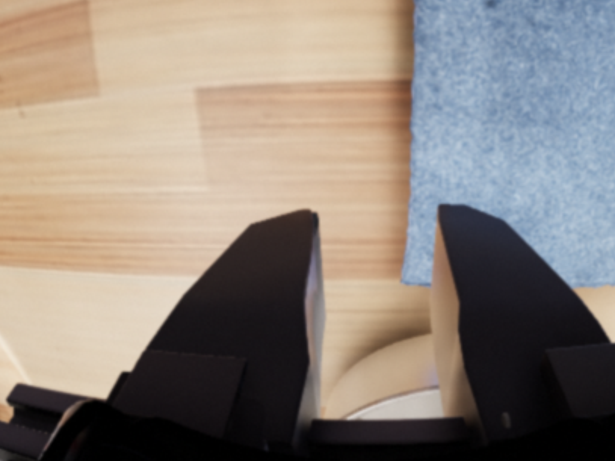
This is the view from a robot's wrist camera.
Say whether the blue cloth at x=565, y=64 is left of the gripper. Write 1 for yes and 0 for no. 0
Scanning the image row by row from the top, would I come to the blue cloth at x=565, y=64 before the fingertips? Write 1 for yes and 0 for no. 1
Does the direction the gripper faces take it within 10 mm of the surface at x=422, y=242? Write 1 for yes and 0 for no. 0
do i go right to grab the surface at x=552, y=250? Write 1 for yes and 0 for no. 1
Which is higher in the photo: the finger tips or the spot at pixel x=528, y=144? the spot at pixel x=528, y=144
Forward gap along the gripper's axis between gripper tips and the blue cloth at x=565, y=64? around 4.6 cm
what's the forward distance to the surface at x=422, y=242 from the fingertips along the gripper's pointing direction around 4.2 cm
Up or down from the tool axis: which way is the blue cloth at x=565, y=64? up
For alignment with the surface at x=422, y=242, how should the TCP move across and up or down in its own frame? 1.3 cm to the right / 1.7 cm down
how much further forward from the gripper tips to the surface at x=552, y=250 around 4.3 cm
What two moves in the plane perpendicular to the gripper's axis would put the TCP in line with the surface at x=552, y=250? 5.2 cm to the right / 2.1 cm down
